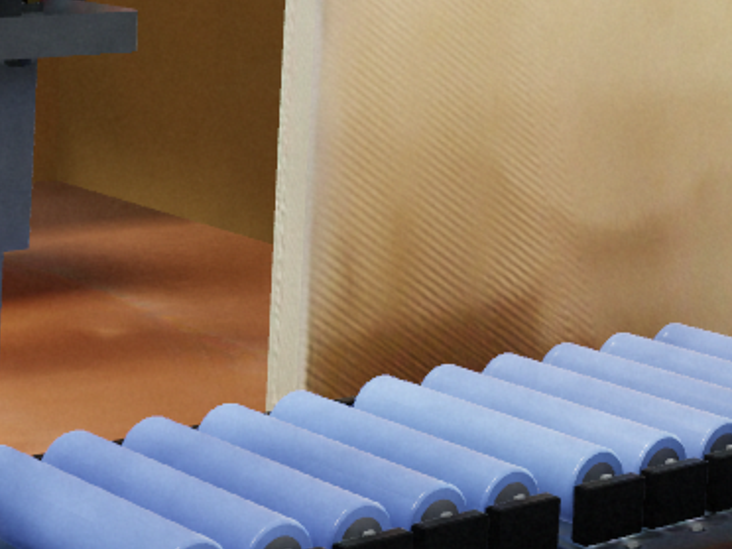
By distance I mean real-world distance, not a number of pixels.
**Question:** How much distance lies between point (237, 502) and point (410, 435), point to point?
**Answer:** 6.1 centimeters

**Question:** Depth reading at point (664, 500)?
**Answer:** 46.5 centimeters

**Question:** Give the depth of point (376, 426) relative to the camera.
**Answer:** 46.5 centimeters

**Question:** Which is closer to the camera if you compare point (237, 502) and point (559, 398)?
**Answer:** point (237, 502)

